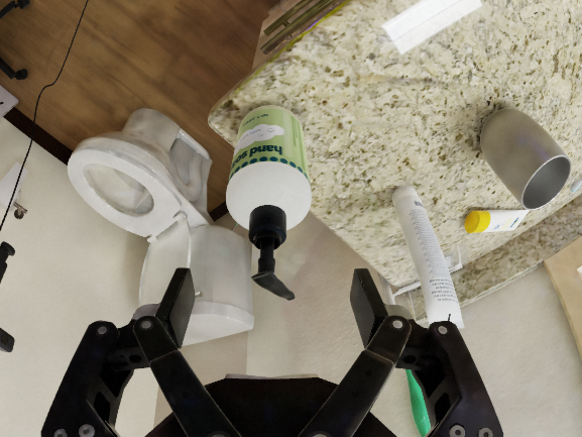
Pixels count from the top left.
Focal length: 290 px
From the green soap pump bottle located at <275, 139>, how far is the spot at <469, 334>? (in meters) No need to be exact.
Roughly 0.54 m.
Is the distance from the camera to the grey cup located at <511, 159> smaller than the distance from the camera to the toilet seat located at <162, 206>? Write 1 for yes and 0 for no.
1
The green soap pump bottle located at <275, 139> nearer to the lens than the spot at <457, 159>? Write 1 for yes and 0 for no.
1
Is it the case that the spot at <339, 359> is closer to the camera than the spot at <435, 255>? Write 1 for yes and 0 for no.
0
